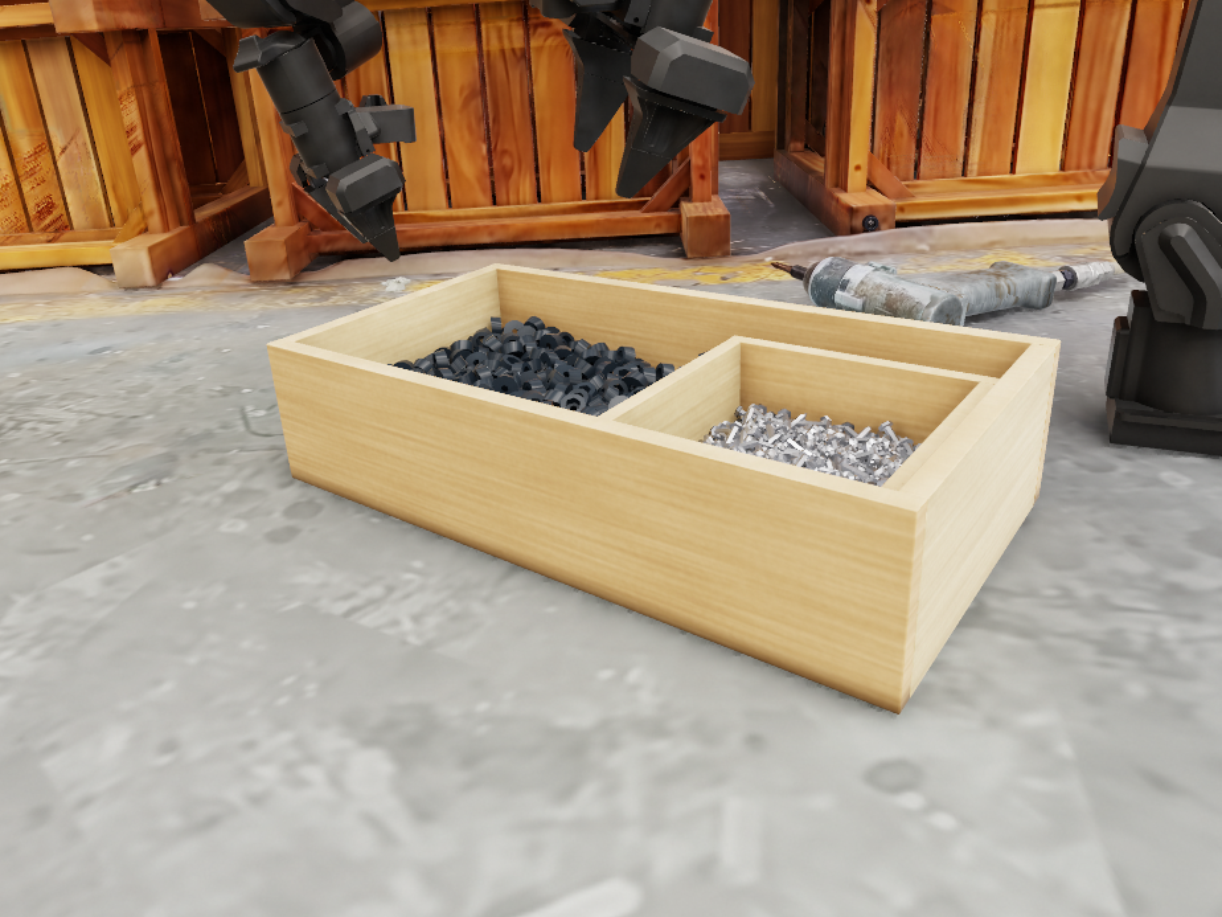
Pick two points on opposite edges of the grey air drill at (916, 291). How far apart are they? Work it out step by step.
Physical span ~ 19.2 cm
Edge pixels: (804, 289), (1054, 295)
Span in the image = sqrt((1054 - 804)**2 + (295 - 289)**2) = 250 px
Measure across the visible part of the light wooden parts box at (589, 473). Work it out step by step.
Physical span ~ 37.8 cm
Edge pixels: (283, 432), (1015, 531)
Span in the image = sqrt((1015 - 283)**2 + (531 - 432)**2) = 739 px
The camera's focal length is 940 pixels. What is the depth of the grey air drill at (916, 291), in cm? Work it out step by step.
Distance from the camera = focal length * physical span / span in the image = 940 * 19.2 / 250 = 72.2 cm
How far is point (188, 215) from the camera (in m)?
1.100
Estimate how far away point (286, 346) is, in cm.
52.2
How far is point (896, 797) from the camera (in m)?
0.309
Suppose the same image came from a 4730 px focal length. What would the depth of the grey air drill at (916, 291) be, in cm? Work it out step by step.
Distance from the camera = focal length * physical span / span in the image = 4730 * 19.2 / 250 = 363.3 cm
